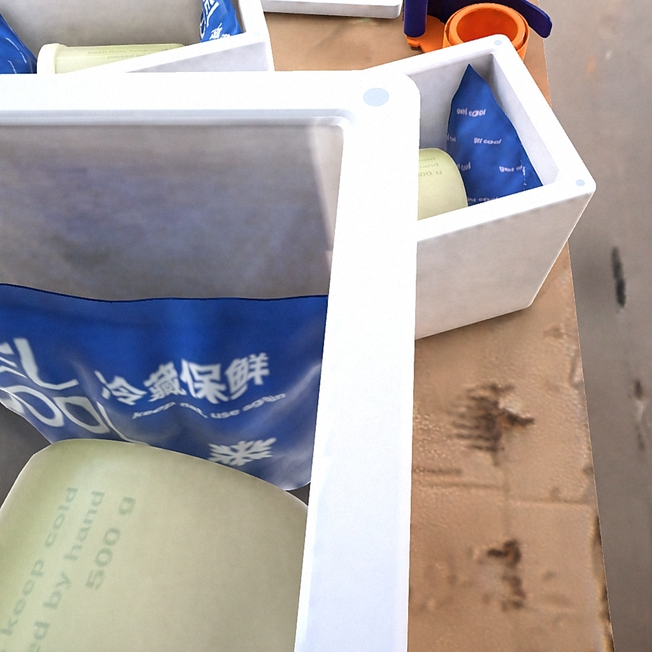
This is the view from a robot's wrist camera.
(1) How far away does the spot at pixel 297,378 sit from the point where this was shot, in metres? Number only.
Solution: 0.146
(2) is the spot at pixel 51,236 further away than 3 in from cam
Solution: Yes
